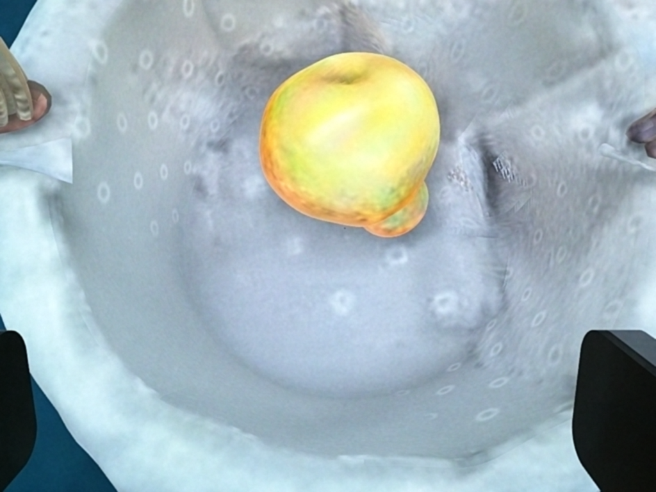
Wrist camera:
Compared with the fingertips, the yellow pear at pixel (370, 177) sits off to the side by 2.0 cm to the right.
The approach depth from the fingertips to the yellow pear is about 11.9 cm.
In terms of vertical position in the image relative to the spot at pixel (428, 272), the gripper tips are further down.
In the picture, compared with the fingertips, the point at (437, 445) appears lower.
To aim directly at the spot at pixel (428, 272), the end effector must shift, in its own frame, down.
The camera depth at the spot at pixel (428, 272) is 25.2 cm.
